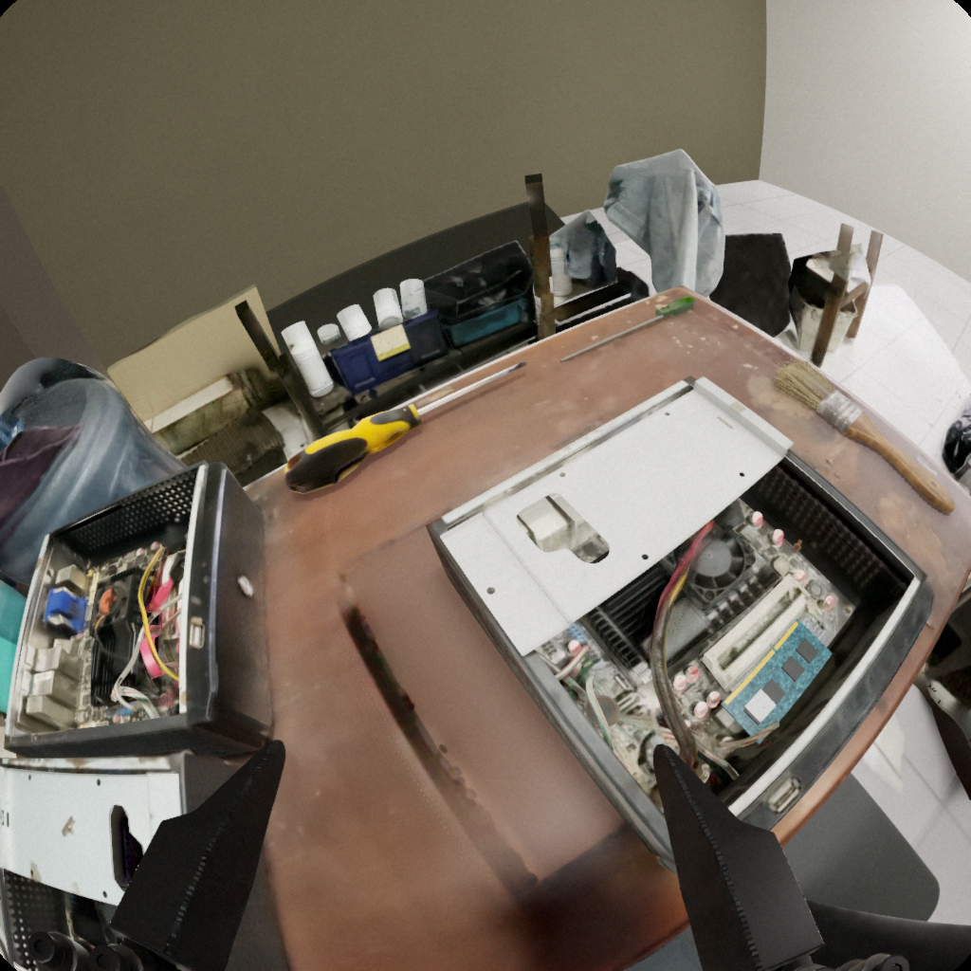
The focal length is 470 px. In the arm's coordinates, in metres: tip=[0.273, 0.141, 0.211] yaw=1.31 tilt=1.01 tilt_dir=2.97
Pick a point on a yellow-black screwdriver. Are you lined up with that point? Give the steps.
Yellow-black screwdriver: pixel (331, 467)
Spot straight below the gripper: (513, 776)
Gap right in the picture ≈ -0.123 m
Gap up in the picture ≈ 0.199 m
Picture right, in the arm's axes = (cos(yaw), sin(yaw)) = (cos(1.31), sin(1.31)) = (0.258, 0.966)
Picture up, in the arm's axes = (-sin(yaw), cos(yaw)) = (-0.966, 0.258)
Move = gap right × picture right + gap up × picture up = -0.123 × (0.258, 0.966) + 0.199 × (-0.966, 0.258) = (-0.224, -0.067) m
New position = tip + move = (0.273, 0.141) + (-0.224, -0.067) = (0.049, 0.074) m
Length of the move = √((-0.224)² + (-0.067)²) = 0.234 m
Lined up (within 0.02 m)? 0.234 ≥ 0.02, so no
